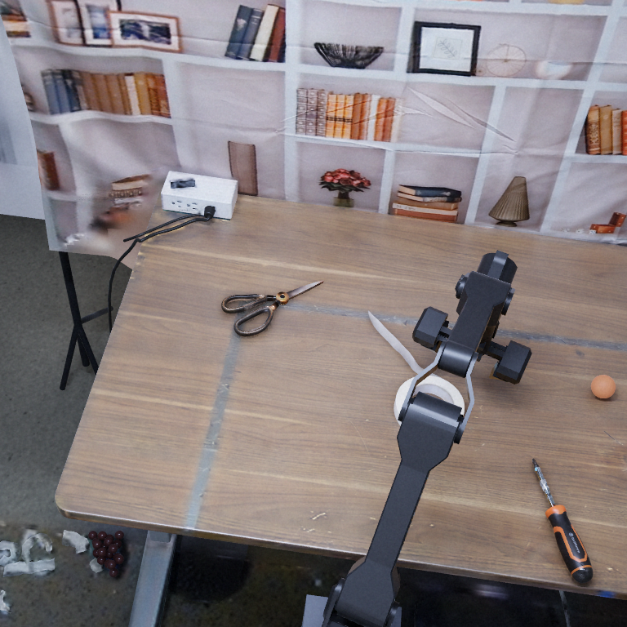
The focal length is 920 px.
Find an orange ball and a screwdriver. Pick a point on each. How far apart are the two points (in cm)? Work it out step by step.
Orange ball: at (600, 385), depth ≈ 158.4 cm
Screwdriver: at (560, 524), depth ≈ 141.9 cm
Offset in the image plane ≈ 23.0 cm
Depth offset = 158.4 - 141.9 = 16.5 cm
Straight-line distance = sqrt(offset in the image plane^2 + depth offset^2) = sqrt(23.0^2 + 16.5^2) = 28.3 cm
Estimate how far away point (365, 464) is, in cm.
149.5
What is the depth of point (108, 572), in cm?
223.6
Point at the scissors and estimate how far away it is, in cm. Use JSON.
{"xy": [259, 298], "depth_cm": 169.1}
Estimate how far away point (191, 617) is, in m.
2.196
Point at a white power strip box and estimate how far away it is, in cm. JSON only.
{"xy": [206, 193], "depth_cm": 179.9}
